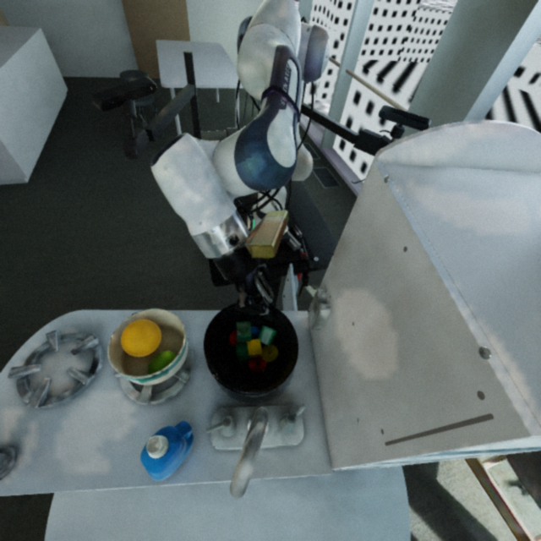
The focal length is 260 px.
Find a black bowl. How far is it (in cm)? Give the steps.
Location: (235, 374)
Edge pixels: (203, 347), (298, 347)
Size in the image = 298 - 203 = 95 px
True size: about 17.1 cm
Distance from the camera = focal length * true size / size in the image = 260 * 17.1 / 95 = 46.8 cm
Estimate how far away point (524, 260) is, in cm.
22.8
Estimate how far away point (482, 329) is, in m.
0.179
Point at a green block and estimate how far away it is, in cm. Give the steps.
Location: (243, 333)
Edge pixels: (243, 322), (244, 342)
Size in the image = sqrt((244 - 243)^2 + (342 - 322)^2) = 20 px
True size: about 3.9 cm
Distance from the camera = focal length * true size / size in the image = 260 * 3.9 / 20 = 50.7 cm
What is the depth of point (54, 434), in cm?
42.2
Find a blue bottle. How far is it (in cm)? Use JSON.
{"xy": [161, 470], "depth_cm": 34.3}
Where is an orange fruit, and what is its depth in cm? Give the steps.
Location: (140, 341)
Edge pixels: (141, 319), (141, 356)
Size in the image = 356 - 319 = 37 px
True size: about 6.3 cm
Distance from the camera = focal length * true size / size in the image = 260 * 6.3 / 37 = 44.3 cm
